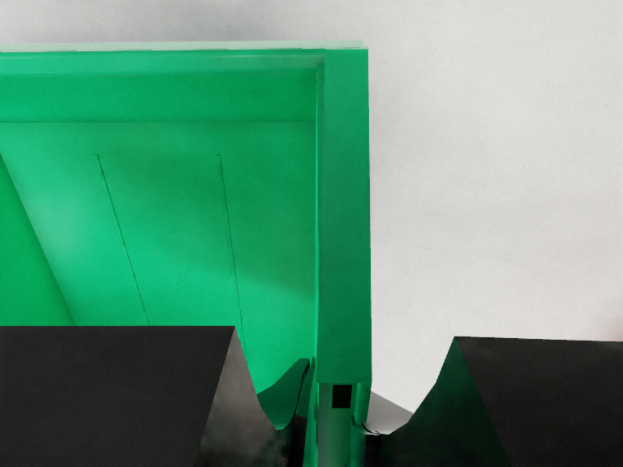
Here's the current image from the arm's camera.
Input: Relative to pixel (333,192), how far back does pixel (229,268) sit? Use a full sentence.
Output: The depth of pixel (229,268) exceeds that of pixel (333,192) by 0.078 metres.
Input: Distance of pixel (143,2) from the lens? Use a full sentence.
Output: Pixel (143,2) is at a depth of 0.180 metres.
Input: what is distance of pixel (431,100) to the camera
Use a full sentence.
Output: The picture puts pixel (431,100) at a depth of 0.193 metres.
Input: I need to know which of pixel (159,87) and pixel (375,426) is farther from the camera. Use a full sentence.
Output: Of pixel (159,87) and pixel (375,426), the more remote from the camera is pixel (159,87).
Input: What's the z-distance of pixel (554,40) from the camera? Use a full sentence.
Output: The distance between the lens and pixel (554,40) is 0.175 metres.
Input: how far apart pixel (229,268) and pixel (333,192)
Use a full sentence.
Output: The distance from pixel (229,268) to pixel (333,192) is 0.087 metres.
